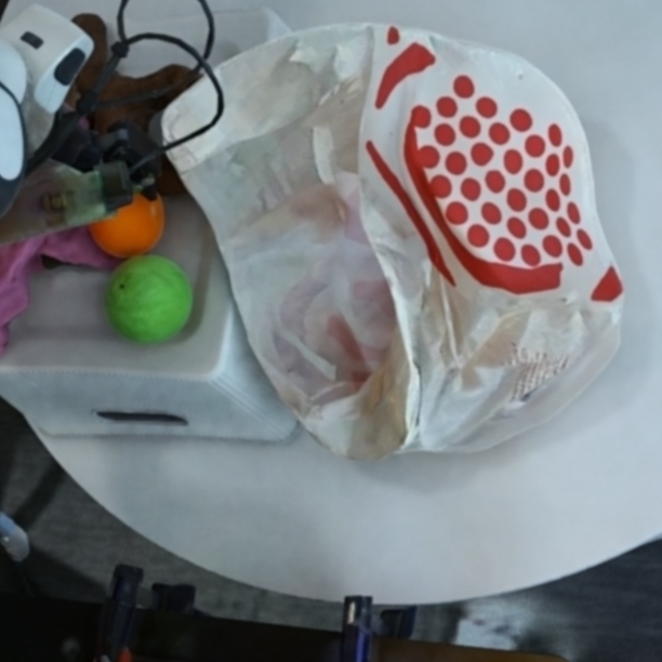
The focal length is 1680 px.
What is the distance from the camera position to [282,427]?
5.086 feet

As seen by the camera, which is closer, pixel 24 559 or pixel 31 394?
pixel 31 394

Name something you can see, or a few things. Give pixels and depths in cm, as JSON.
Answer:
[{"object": "round green fruit", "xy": [150, 287], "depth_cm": 141.4}, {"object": "white bag", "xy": [378, 227], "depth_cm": 137.7}]

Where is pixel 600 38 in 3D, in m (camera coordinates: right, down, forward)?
(0.254, -0.276, 1.582)

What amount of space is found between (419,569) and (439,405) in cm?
17.0

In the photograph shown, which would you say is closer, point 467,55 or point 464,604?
point 467,55

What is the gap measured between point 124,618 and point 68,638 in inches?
2.83

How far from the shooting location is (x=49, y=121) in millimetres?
1273

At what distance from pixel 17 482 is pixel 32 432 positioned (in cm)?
8.2

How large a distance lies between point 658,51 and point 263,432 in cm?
50.8

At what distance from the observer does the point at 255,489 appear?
1.565 meters

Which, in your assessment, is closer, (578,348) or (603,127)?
(578,348)

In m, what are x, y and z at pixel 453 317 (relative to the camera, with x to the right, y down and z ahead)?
(0.102, -0.011, 1.395)

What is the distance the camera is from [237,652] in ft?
4.775

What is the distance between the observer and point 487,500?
1.482 meters

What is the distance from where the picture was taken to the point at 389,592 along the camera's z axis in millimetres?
1488

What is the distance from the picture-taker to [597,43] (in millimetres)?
1582

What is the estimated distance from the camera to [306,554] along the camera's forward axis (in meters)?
1.527
